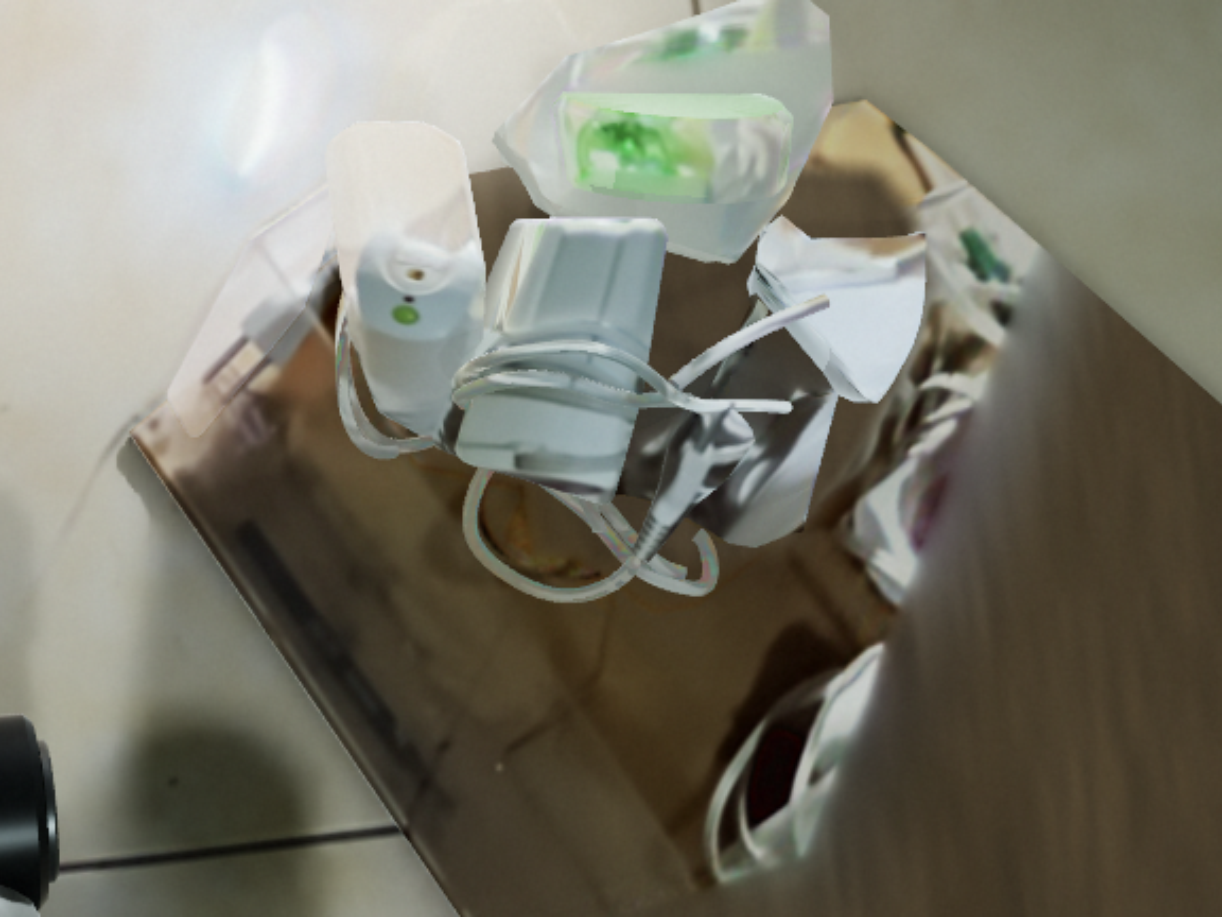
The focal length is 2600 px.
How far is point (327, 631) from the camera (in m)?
1.06
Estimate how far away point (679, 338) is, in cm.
112.0
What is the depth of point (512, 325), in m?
1.00
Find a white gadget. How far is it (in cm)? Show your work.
Pixel: (429, 226)
Edges: (344, 291), (485, 284)
Apparent size = sqrt((485 - 344)^2 + (291 - 284)^2) = 141 px
Actual size: about 5.5 cm
Distance from the camera = focal length * actual size / apparent size = 2600 * 5.5 / 141 = 101.4 cm
